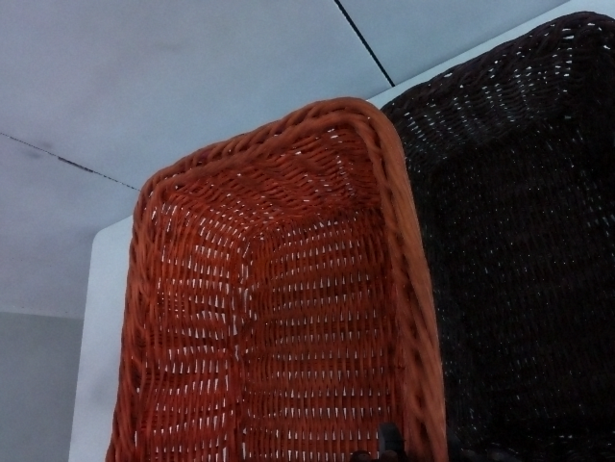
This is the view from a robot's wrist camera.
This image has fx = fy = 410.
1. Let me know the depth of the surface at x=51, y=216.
~67.8 cm.
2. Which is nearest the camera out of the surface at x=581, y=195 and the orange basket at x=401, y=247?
The orange basket at x=401, y=247.
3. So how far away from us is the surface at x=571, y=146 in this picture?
~33.3 cm.
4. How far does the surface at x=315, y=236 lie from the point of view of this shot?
~29.5 cm.
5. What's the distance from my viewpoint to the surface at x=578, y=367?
~29.0 cm.
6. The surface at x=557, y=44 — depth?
~29.0 cm.
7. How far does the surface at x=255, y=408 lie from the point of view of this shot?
~28.8 cm.
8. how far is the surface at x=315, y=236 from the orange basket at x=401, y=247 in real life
~11.9 cm.
